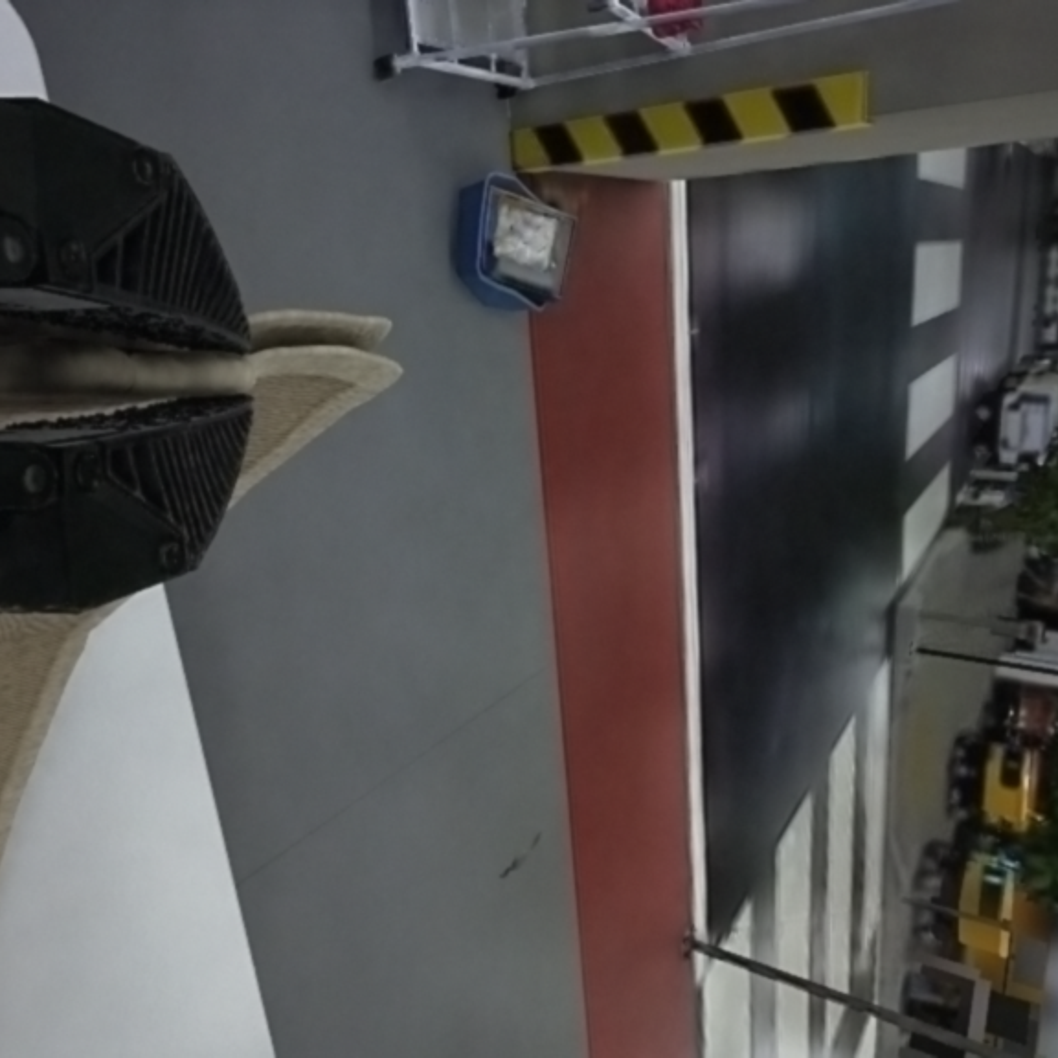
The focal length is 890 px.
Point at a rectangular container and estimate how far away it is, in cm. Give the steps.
Location: (544, 281)
Edges: (515, 289), (533, 200)
Size in the image = sqrt((533 - 515)^2 + (289 - 200)^2) = 91 px
Physical size ≈ 19.7 cm
Depth = focal length * physical size / size in the image = 890 * 19.7 / 91 = 192.7 cm
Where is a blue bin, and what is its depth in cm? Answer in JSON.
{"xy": [467, 228], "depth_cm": 186.3}
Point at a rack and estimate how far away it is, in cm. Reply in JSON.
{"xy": [500, 30], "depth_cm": 183.2}
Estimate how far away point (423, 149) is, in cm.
178.4
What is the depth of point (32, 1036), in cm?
46.0
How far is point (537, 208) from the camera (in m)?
1.96
